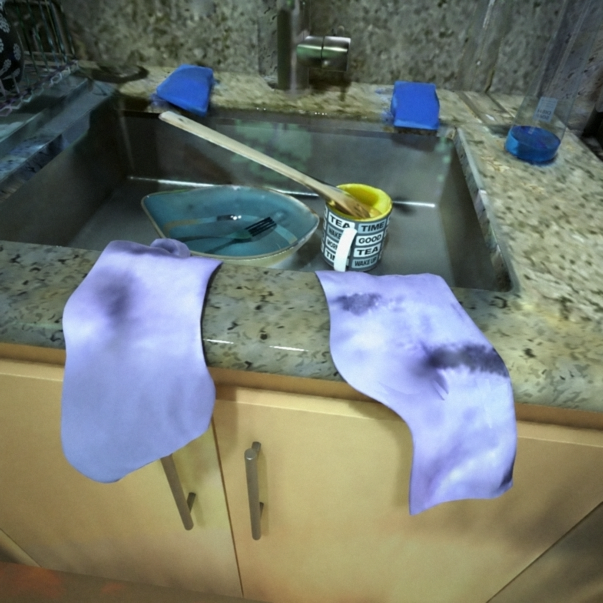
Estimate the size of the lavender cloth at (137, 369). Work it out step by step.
Physical size ≈ 17.9 cm
Opposite edges: (131, 472), (146, 245)
Size in pixels = √((146 - 131)² + (472 - 245)²) = 227 px
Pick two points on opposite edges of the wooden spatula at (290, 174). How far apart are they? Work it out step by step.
Physical size ≈ 31.6 cm
Opposite edges: (167, 111), (370, 215)
Size in pixels = √((370 - 167)² + (215 - 111)²) = 228 px
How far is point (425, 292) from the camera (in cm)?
34.4
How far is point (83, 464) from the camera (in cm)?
31.2
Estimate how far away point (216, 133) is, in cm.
60.7
